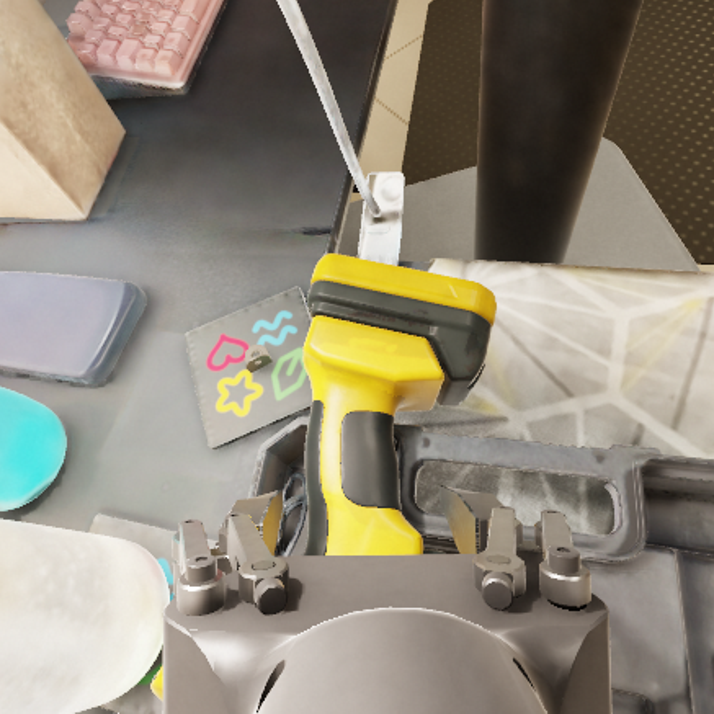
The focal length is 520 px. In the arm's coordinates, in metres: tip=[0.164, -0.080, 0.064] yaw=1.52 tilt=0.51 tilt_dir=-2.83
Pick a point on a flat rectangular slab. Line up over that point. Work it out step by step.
Flat rectangular slab: at (26, 309)
Spot straight below the gripper: (368, 502)
Error right in the image ≈ -0.247 m
Error up in the image ≈ 0.152 m
Image right, in the arm's axes = (cos(yaw), sin(yaw)) = (cos(1.52), sin(1.52)) = (0.051, 0.999)
Image up, in the arm's axes = (-sin(yaw), cos(yaw)) = (-0.999, 0.051)
Move = error right × image right + error up × image up = -0.247 × (0.051, 0.999) + 0.152 × (-0.999, 0.051) = (-0.164, -0.239) m
New position = tip + move = (0.164, -0.080) + (-0.164, -0.239) = (0.000, -0.319) m
Length of the move = √((-0.164)² + (-0.239)²) = 0.290 m
Already lined up (within 0.02 m)? 0.290 ≥ 0.02, so no
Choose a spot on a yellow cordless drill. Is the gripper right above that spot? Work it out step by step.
Yellow cordless drill: at (371, 396)
Spot straight below the gripper: (368, 502)
Error right in the image ≈ 0.008 m
Error up in the image ≈ 0.041 m
Image right, in the arm's axes = (cos(yaw), sin(yaw)) = (cos(1.52), sin(1.52)) = (0.051, 0.999)
Image up, in the arm's axes = (-sin(yaw), cos(yaw)) = (-0.999, 0.051)
Move = error right × image right + error up × image up = 0.008 × (0.051, 0.999) + 0.041 × (-0.999, 0.051) = (-0.041, 0.010) m
New position = tip + move = (0.164, -0.080) + (-0.041, 0.010) = (0.123, -0.070) m
Length of the move = √((-0.041)² + 0.010²) = 0.042 m
Lined up (within 0.02 m)? 0.042 ≥ 0.02, so no
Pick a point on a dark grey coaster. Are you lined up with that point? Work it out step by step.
Dark grey coaster: at (219, 345)
Spot straight below the gripper: (368, 502)
Error right in the image ≈ -0.100 m
Error up in the image ≈ 0.111 m
Image right, in the arm's axes = (cos(yaw), sin(yaw)) = (cos(1.52), sin(1.52)) = (0.051, 0.999)
Image up, in the arm's axes = (-sin(yaw), cos(yaw)) = (-0.999, 0.051)
Move = error right × image right + error up × image up = -0.100 × (0.051, 0.999) + 0.111 × (-0.999, 0.051) = (-0.116, -0.094) m
New position = tip + move = (0.164, -0.080) + (-0.116, -0.094) = (0.048, -0.174) m
Length of the move = √((-0.116)² + (-0.094)²) = 0.149 m
Lined up (within 0.02 m)? 0.149 ≥ 0.02, so no
